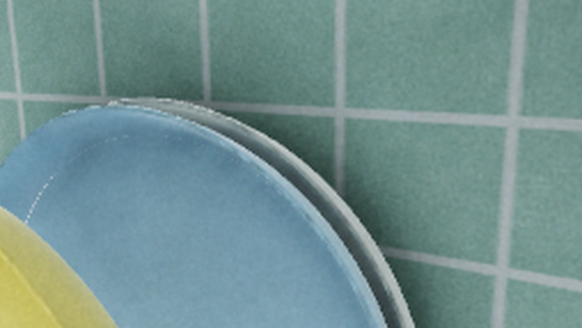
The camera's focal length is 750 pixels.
distance from camera to the spot at pixel column 159, row 290?
=> 0.246m or so.
distance from camera to the spot at pixel column 172, row 83?
=> 0.248m or so.
distance from camera to the spot at pixel column 392, row 83?
=> 0.206m or so.
